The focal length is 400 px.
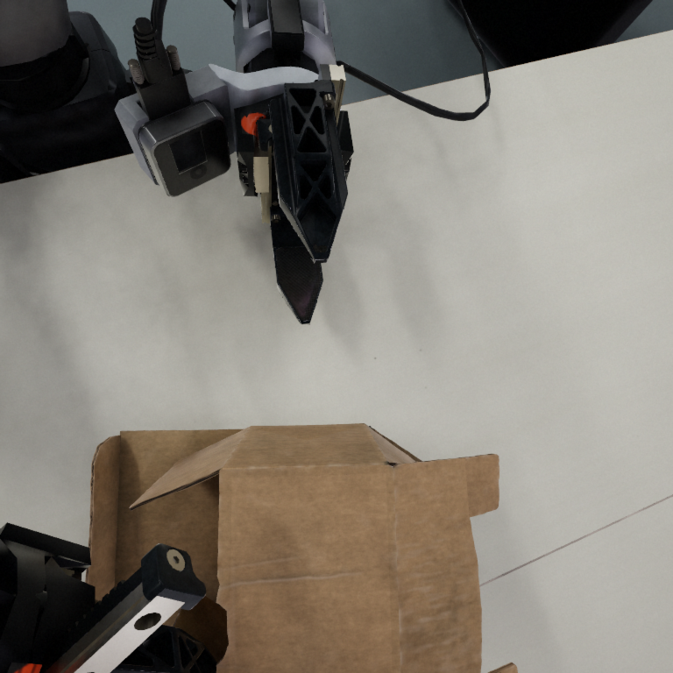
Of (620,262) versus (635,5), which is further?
(635,5)

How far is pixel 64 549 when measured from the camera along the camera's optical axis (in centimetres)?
12.8

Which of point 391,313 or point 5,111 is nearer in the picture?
point 391,313

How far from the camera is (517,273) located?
332 millimetres

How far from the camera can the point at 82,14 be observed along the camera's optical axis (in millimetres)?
363

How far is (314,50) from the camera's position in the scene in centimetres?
22.1

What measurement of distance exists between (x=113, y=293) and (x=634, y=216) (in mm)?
443

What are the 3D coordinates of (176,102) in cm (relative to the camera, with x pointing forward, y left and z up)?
(19.1, 7.7, 11.3)

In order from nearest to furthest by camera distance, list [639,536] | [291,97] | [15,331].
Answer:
[291,97] → [15,331] → [639,536]

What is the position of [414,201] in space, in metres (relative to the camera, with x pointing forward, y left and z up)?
(0.331, -0.066, 0.113)

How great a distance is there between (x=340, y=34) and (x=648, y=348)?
1.350 metres

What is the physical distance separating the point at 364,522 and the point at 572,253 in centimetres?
30.9

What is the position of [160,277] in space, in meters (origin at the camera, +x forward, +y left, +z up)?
(0.296, 0.132, 0.044)

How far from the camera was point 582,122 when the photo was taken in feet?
1.193

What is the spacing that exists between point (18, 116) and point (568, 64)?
0.500 meters

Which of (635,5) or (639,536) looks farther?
(635,5)

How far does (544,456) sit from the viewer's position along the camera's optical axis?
310 mm

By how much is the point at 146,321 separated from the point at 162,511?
14.3 centimetres

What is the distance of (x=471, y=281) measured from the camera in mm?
326

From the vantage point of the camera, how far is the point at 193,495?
203 mm

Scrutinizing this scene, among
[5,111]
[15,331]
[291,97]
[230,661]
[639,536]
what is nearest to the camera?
[230,661]

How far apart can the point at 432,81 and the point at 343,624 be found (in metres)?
1.478

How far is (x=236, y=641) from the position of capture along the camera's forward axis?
137mm
